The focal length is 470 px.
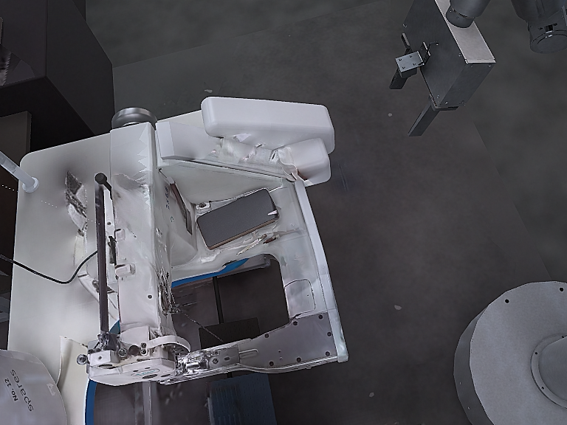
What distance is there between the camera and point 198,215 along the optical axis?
3.307ft

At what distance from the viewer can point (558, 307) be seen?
4.393 ft

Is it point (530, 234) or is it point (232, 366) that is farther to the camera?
point (530, 234)

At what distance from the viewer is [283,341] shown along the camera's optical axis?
34.53 inches

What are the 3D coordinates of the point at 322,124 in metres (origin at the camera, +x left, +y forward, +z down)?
(-0.083, 0.995, -0.188)

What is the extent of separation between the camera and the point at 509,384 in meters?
1.27

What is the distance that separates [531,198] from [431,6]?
54.01 inches

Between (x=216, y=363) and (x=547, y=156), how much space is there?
5.273ft

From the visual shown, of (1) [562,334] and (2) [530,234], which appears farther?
(2) [530,234]

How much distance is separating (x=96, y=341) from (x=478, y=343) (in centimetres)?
105.4

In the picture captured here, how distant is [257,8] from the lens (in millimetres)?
2410

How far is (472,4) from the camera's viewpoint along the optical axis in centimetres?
58.6

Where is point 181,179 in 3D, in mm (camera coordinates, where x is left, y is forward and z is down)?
(197, 899, -63)

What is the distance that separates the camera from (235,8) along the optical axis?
243.0 centimetres

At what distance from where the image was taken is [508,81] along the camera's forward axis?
2.03 m

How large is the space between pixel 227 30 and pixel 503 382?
1977mm

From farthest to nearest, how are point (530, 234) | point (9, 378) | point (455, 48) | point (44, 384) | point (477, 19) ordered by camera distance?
point (477, 19) > point (530, 234) > point (44, 384) > point (9, 378) > point (455, 48)
